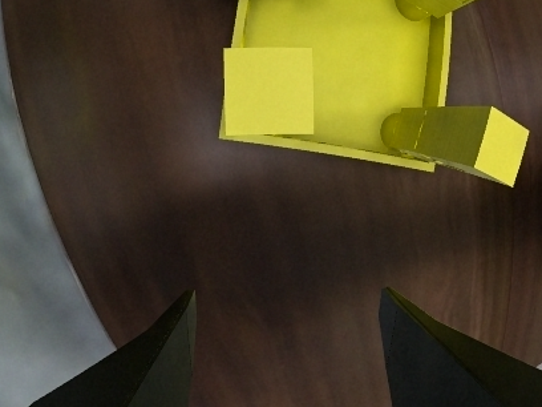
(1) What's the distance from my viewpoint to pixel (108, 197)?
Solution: 24.9 centimetres
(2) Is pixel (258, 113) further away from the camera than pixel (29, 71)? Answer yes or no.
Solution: no
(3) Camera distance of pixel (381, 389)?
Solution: 32.1 centimetres
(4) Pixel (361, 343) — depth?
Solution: 29.9 centimetres
